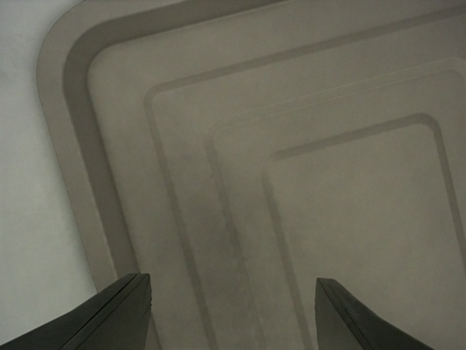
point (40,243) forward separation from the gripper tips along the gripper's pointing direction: 6.3 centimetres
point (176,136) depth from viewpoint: 23.6 centimetres
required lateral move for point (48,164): left
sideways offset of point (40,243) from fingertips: 9.0 centimetres to the left
